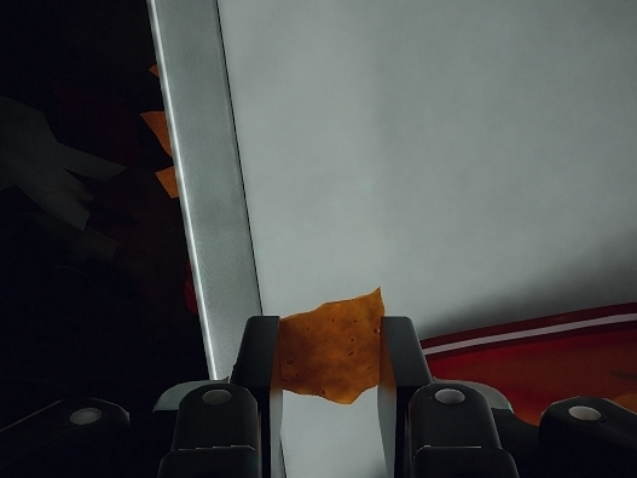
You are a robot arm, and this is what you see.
how far away is the spot at x=325, y=318 from the camera in this shot
[cm] Write numbers in words.
=> Sixteen centimetres.
Could you figure out which of the spot at x=335, y=363 and the spot at x=584, y=52 is farther away?
=> The spot at x=584, y=52.
Not the pixel distance, the real one: how far is the spot at x=143, y=445 from the corn chip at x=348, y=337? [cm] Write numbers in words.
=> Six centimetres.
How far is the spot at x=310, y=462 from where the picture was taken? [cm] Write numbers in words.
=> Twenty-five centimetres.
Is it the spot at x=143, y=445 or the corn chip at x=348, y=337 that's closer to the camera?
=> The spot at x=143, y=445.
What's the distance from my viewpoint to the spot at x=175, y=87? [cm] Write numbers in words.
=> Twenty-one centimetres.
